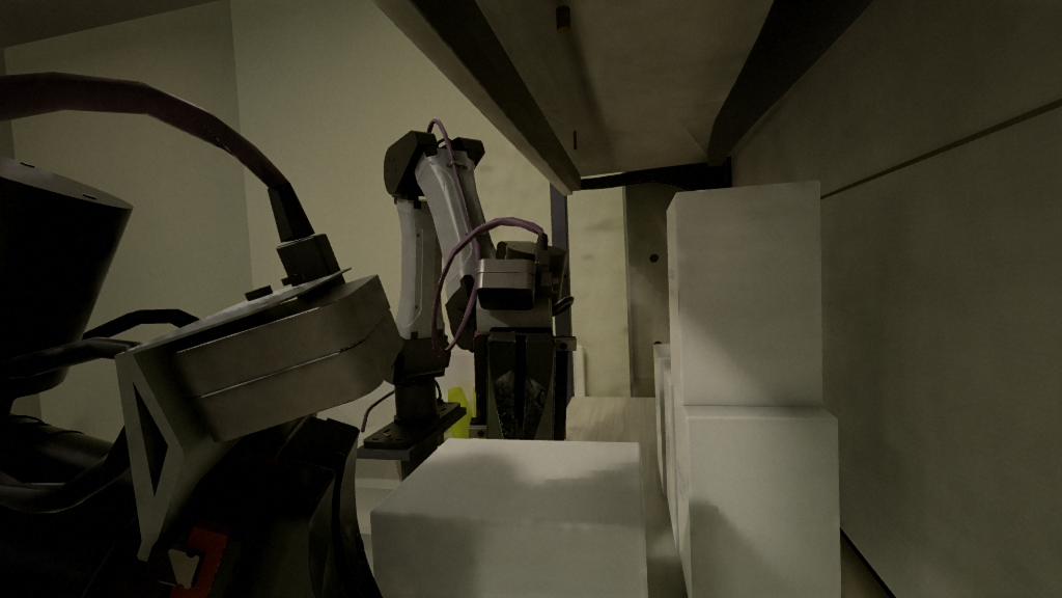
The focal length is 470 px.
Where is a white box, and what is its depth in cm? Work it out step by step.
Position in the image: (718, 346)
Opposite edges: (743, 186), (746, 405)
Size in the image = √((746 - 743)² + (405 - 186)²) = 219 px
Physical size ≈ 14.7 cm
Depth = focal length × physical size / size in the image = 470 × 14.7 / 219 = 31.5 cm
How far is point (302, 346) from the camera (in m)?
0.102
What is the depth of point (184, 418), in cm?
10.3
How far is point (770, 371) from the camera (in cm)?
31.4
